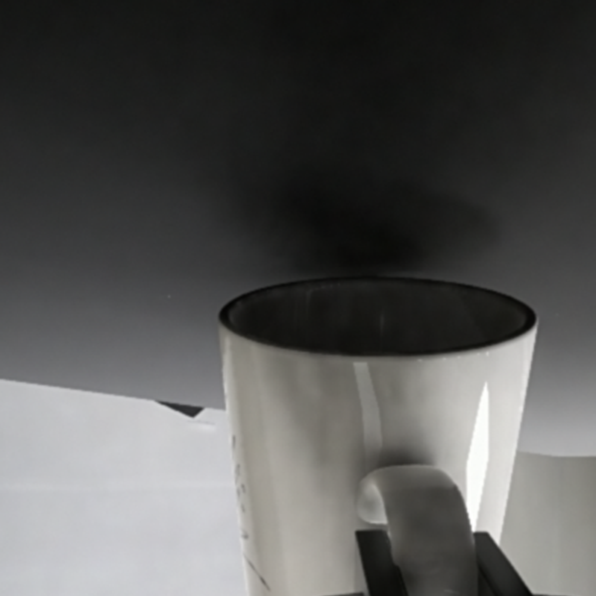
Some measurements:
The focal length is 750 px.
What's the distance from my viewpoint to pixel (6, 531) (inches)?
33.0 inches
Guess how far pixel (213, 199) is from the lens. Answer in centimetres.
18.8 centimetres
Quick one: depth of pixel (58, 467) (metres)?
0.914 metres
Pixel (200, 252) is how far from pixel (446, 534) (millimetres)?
117 millimetres
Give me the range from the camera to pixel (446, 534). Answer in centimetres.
14.2 centimetres
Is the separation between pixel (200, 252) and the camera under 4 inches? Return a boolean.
false
